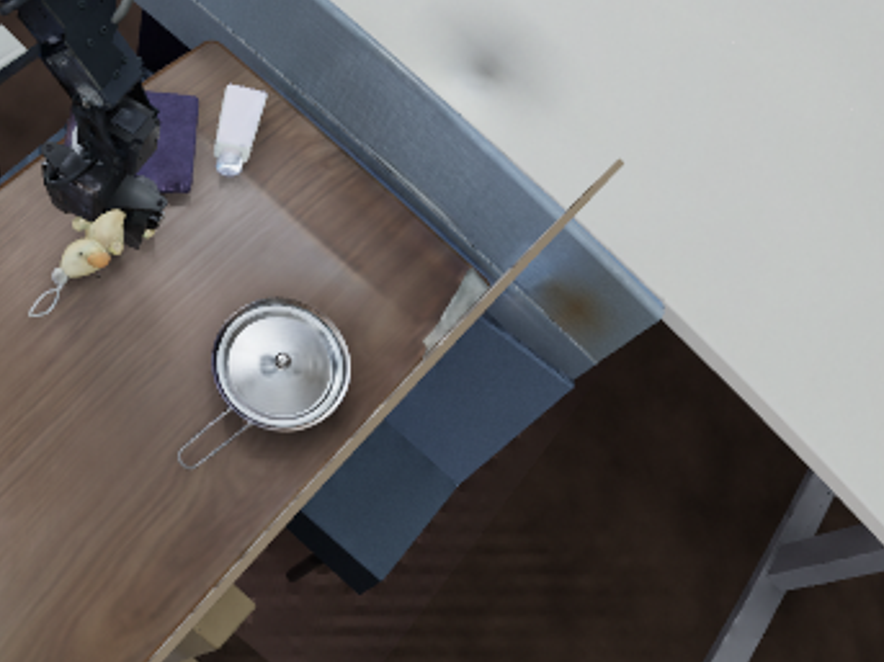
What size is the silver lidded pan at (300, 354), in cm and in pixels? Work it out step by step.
True size ≈ 9.8 cm
Edge pixels: (216, 367), (342, 367)
Size in pixels = 342 - 216 = 126 px
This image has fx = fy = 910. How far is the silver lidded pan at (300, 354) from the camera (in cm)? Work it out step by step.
Distance from the camera = focal length · true size / size in pixels = 910 · 9.8 / 126 = 70.8 cm
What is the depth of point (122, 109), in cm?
50.4
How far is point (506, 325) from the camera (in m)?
0.841
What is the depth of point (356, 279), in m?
0.746
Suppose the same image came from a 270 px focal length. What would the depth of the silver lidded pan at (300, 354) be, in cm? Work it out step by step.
Distance from the camera = focal length · true size / size in pixels = 270 · 9.8 / 126 = 21.0 cm
